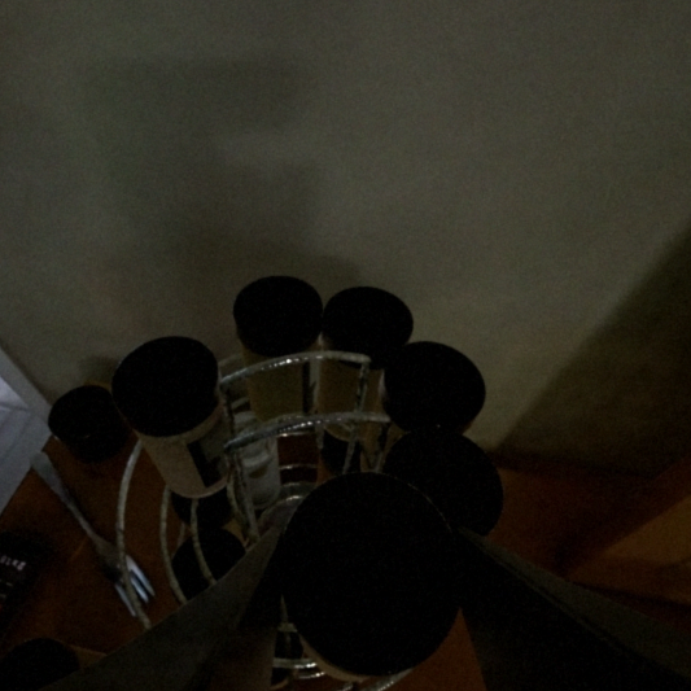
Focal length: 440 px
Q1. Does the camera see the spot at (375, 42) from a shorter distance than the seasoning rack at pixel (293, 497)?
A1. yes

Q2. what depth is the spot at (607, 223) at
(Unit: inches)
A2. The depth is 9.8 in.

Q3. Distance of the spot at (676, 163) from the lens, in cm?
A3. About 21.8 cm.

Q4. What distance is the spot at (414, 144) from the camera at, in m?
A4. Looks like 0.228 m.

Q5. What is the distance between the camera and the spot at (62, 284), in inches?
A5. Somewhere near 14.5 in.

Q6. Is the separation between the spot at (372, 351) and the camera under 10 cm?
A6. no

